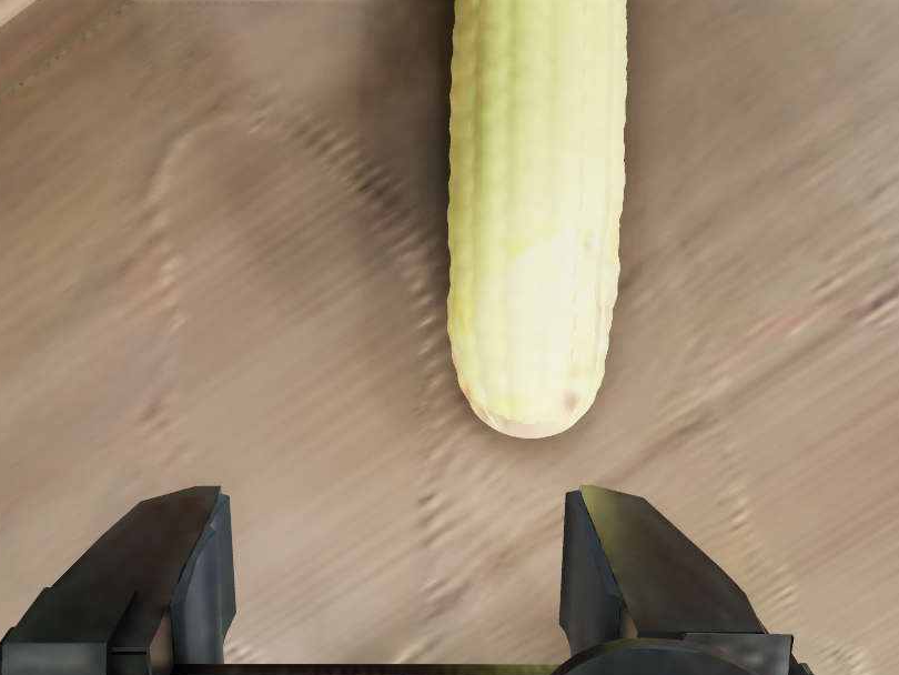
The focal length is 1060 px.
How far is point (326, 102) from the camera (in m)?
0.221
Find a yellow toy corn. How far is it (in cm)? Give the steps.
Location: (563, 79)
Edges: (447, 215), (619, 218)
Apparent size = sqrt((619 - 447)**2 + (218 - 215)**2) = 172 px
Actual size ~ 3.3 cm
Depth = focal length * actual size / apparent size = 1060 * 3.3 / 172 = 20.3 cm
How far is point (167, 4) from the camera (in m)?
0.218
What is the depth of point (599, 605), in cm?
12.9
